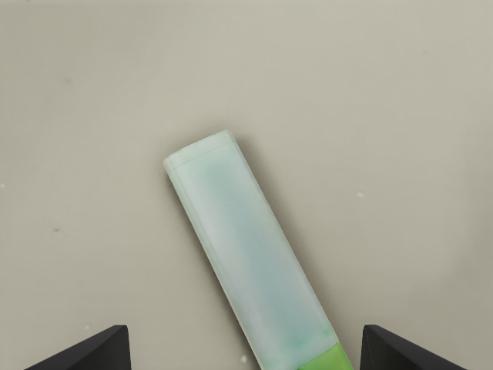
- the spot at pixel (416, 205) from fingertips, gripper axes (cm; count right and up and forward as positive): [6.6, 0.2, 8.7]
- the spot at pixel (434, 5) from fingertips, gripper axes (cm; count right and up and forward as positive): [7.9, 7.8, 12.7]
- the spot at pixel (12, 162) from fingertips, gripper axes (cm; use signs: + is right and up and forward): [-7.8, 2.5, 6.6]
